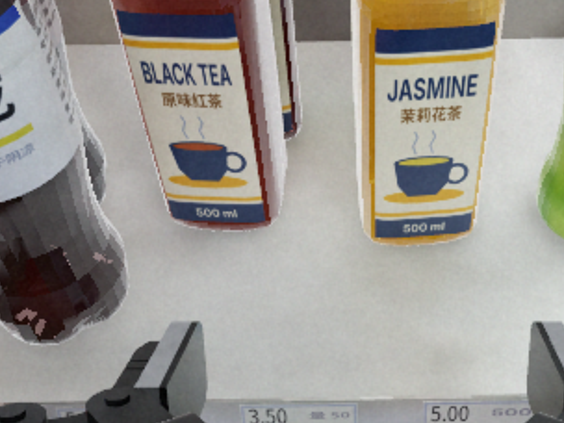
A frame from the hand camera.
<question>What is the depth value of the red tea bottle at pixel x=230, y=91?</question>
<answer>35.3 centimetres</answer>
<question>Say the depth of the golden bottle at pixel x=435, y=56.</question>
<answer>32.1 centimetres</answer>
<question>farther from camera: the spot at pixel x=67, y=12 than the spot at pixel x=548, y=418? True or false?</question>
<answer>true</answer>
<question>please estimate depth for the spot at pixel x=405, y=30</question>
<answer>31.3 centimetres</answer>
<question>When you look at this photo, can you tell me which of the two, the spot at pixel x=30, y=140 or the spot at pixel x=145, y=104, is positioned farther away from the camera that took it?</question>
<answer>the spot at pixel x=145, y=104</answer>
